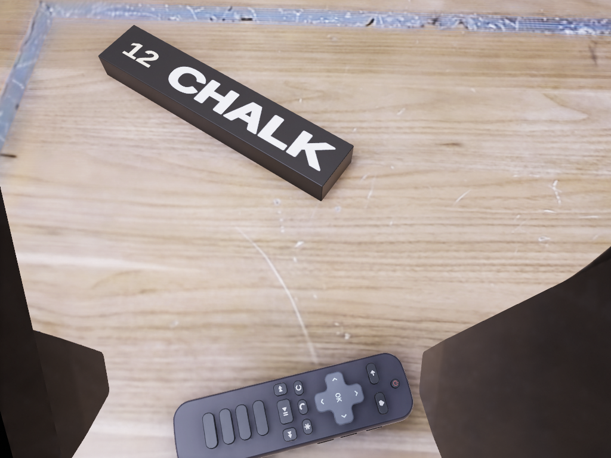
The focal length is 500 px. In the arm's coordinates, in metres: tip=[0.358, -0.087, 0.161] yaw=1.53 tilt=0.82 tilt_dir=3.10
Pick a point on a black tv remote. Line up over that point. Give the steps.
Black tv remote: pixel (267, 423)
Where the gripper would land: (286, 428)
Offset right in the image: about -0.011 m
Offset up in the image: about 0.003 m
Image right, in the arm's axes = (cos(yaw), sin(yaw)) = (cos(1.53), sin(1.53)) = (0.041, 0.999)
Image up, in the arm's axes = (-sin(yaw), cos(yaw)) = (-0.999, 0.041)
Move = offset right * image right + offset up * image up = -0.011 * (0.041, 0.999) + 0.003 * (-0.999, 0.041) = (-0.003, -0.011) m
New position = tip + move = (0.358, -0.087) + (-0.003, -0.011) = (0.355, -0.098) m
Length of the move = sqrt((-0.003)^2 + (-0.011)^2) = 0.011 m
Lined up already (within 0.02 m)? 0.011 < 0.02, so yes
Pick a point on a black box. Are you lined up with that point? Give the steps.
Black box: pixel (311, 148)
Where the gripper would land: (286, 428)
Offset right in the image: about 0.014 m
Offset up in the image: about 0.191 m
Image right, in the arm's axes = (cos(yaw), sin(yaw)) = (cos(1.53), sin(1.53)) = (0.041, 0.999)
Image up, in the arm's axes = (-sin(yaw), cos(yaw)) = (-0.999, 0.041)
Move = offset right * image right + offset up * image up = 0.014 * (0.041, 0.999) + 0.191 * (-0.999, 0.041) = (-0.190, 0.022) m
New position = tip + move = (0.358, -0.087) + (-0.190, 0.022) = (0.168, -0.065) m
Length of the move = sqrt((-0.190)^2 + 0.022^2) = 0.191 m
Lined up (within 0.02 m)? 0.191 >= 0.02, so no
